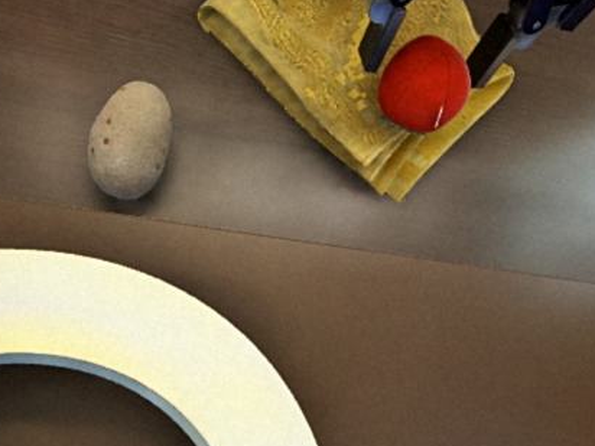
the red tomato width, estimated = 5.2 centimeters.
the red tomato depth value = 22.4 centimeters.
